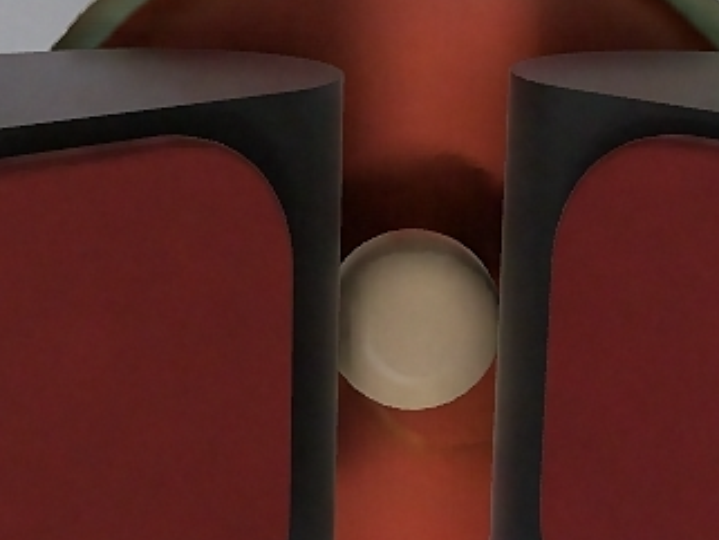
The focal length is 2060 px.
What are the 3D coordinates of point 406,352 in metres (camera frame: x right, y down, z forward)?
(0.003, 0.006, 0.146)

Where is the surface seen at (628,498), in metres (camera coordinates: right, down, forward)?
(0.017, 0.014, 0.129)

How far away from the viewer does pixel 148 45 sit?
150mm

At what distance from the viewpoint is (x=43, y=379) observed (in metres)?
0.114

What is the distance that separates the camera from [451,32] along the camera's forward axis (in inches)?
6.00

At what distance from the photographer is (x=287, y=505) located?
0.131m

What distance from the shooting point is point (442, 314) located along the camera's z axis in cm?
14.5

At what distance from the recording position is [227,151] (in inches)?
4.82

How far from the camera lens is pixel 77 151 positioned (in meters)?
0.116

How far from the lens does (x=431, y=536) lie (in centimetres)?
16.1

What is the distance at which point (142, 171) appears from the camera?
11.7 centimetres

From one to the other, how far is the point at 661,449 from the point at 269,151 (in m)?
0.030

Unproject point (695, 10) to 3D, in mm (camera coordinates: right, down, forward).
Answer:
(25, -19, 154)
